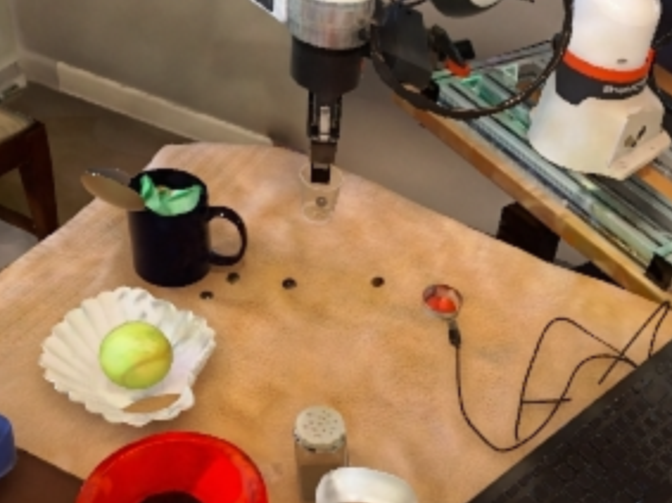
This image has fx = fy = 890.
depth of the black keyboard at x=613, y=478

78.9 cm

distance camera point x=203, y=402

86.2 cm

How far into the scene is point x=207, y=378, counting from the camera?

88.4 cm

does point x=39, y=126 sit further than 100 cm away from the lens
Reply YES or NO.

YES

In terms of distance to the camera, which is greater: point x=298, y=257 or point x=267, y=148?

point x=267, y=148

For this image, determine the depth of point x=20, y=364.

88.6 cm

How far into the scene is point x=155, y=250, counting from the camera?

94.8 cm

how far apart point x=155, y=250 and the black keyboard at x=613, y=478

51.1 cm

